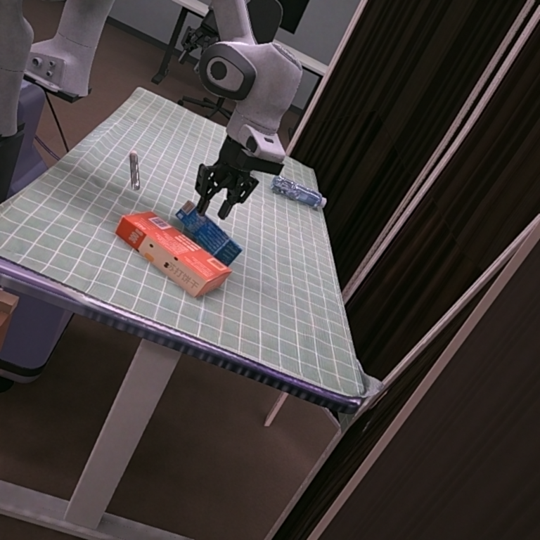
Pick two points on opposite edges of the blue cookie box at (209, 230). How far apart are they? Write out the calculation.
True size ~ 5.1 cm
Edge pixels: (199, 242), (216, 224)
Size in the image = sqrt((216 - 199)**2 + (242 - 224)**2) = 25 px
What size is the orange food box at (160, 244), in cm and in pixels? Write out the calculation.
True size ~ 22.8 cm
Edge pixels: (121, 216), (217, 287)
Size in the image = sqrt((217 - 121)**2 + (287 - 216)**2) = 119 px
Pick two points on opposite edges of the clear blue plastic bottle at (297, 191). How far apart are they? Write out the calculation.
True size ~ 16.3 cm
Edge pixels: (272, 181), (320, 202)
Size in the image = sqrt((320 - 272)**2 + (202 - 181)**2) = 52 px
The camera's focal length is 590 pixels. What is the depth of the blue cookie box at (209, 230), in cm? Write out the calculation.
Distance from the camera = focal length * true size / size in the image = 590 * 5.1 / 25 = 120.4 cm
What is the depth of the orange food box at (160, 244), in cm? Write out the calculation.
Distance from the camera = focal length * true size / size in the image = 590 * 22.8 / 119 = 113.0 cm
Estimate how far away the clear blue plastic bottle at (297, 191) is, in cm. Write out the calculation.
Distance from the camera = focal length * true size / size in the image = 590 * 16.3 / 52 = 184.9 cm
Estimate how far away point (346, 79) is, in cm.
214.5
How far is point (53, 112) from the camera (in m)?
1.84
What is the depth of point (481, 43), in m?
1.98
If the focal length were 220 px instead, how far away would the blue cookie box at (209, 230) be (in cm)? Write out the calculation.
Distance from the camera = focal length * true size / size in the image = 220 * 5.1 / 25 = 44.9 cm
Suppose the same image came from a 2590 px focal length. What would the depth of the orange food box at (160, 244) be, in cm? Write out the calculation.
Distance from the camera = focal length * true size / size in the image = 2590 * 22.8 / 119 = 496.2 cm
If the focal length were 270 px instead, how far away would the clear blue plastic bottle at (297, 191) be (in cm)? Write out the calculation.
Distance from the camera = focal length * true size / size in the image = 270 * 16.3 / 52 = 84.6 cm
